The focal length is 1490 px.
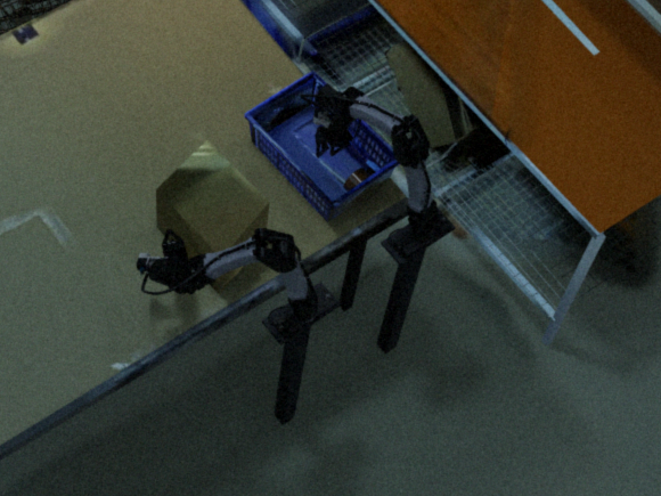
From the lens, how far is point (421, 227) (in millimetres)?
4432

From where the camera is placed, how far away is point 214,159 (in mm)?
4421

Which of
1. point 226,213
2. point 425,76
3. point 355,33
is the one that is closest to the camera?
point 226,213

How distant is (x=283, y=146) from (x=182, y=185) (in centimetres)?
48.3

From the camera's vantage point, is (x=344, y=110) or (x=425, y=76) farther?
(x=425, y=76)

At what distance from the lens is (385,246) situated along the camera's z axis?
15.011 ft

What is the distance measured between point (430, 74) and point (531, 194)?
1.892 ft

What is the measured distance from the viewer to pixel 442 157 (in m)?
5.33

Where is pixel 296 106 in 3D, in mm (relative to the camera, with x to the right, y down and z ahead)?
(-108, -453, 4768)

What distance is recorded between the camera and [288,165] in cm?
459.0

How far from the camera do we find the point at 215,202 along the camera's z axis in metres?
4.35

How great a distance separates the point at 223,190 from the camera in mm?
4370

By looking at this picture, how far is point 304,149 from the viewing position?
473.4cm

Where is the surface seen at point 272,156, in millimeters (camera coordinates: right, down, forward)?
(-180, -285, 4659)

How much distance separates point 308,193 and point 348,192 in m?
0.15

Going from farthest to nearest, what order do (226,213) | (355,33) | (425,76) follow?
(355,33), (425,76), (226,213)

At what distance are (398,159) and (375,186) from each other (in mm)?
350

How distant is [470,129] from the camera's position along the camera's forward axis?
5.56m

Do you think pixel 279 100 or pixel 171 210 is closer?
pixel 171 210

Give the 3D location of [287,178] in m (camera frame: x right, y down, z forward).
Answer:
(-0.134, -0.218, 4.669)

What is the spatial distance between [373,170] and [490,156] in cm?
70.0

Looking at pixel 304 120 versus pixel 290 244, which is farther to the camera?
pixel 304 120

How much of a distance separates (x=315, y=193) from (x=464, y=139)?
2.856ft
